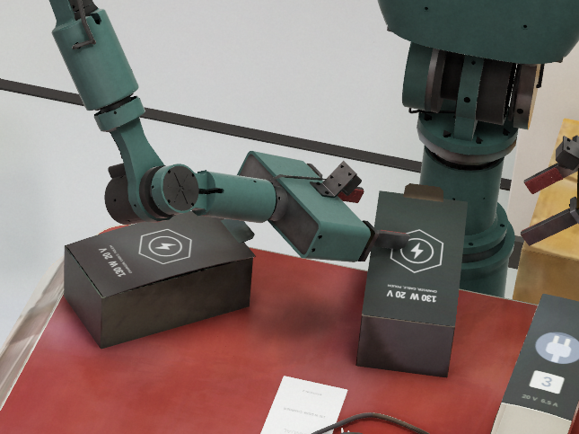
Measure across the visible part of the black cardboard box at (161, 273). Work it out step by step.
Actual size ~ 20.8 cm
Opposite edges: (67, 300), (249, 248)
Size in the image = sqrt((249 - 67)**2 + (300 - 248)**2) = 189 px
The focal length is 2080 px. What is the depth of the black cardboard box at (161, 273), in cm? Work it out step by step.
Distance = focal length * actual size / size in the image = 2080 * 20.8 / 189 = 228.9 cm
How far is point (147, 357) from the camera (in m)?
2.250
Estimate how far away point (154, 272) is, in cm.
224.9
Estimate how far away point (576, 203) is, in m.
2.162
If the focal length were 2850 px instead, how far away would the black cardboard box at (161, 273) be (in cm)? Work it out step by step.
Distance = focal length * actual size / size in the image = 2850 * 20.8 / 189 = 313.7 cm
